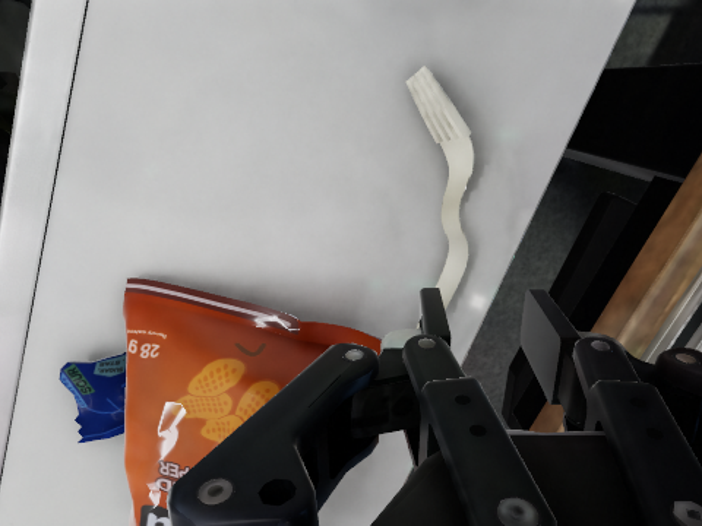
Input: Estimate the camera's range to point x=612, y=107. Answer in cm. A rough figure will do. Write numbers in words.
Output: forty-one centimetres
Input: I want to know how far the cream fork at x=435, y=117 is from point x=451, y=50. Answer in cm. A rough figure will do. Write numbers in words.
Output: three centimetres
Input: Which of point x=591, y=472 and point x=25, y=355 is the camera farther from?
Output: point x=25, y=355
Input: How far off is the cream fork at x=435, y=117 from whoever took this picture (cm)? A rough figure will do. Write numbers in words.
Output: twenty centimetres
